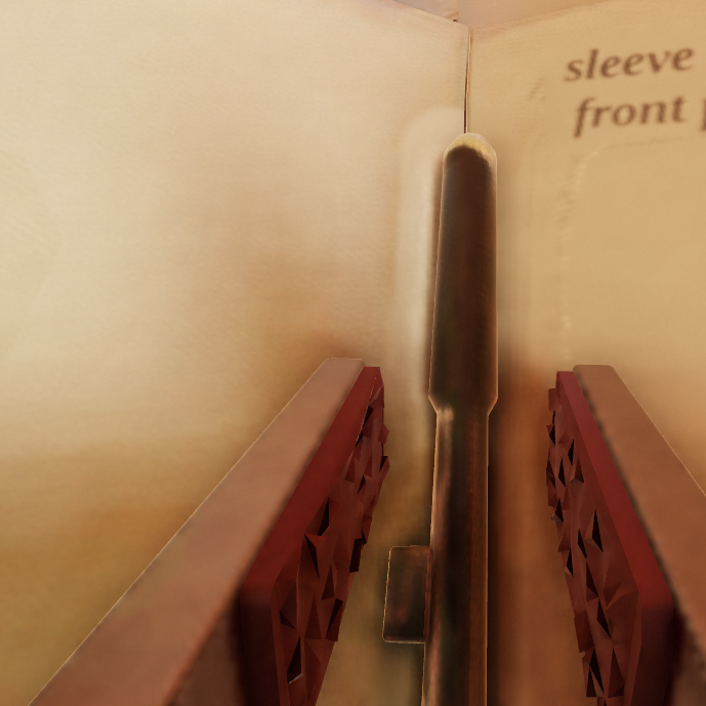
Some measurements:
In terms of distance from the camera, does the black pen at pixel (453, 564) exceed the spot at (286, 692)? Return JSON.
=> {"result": true}
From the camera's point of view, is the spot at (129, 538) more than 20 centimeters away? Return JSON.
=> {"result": false}
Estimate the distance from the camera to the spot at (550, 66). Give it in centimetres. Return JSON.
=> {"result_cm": 12.6}
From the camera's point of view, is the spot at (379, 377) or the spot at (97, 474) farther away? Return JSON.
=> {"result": "spot at (97, 474)"}
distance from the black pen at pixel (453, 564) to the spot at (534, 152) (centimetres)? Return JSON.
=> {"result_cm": 9.0}
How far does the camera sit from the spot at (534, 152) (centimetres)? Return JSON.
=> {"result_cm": 11.7}
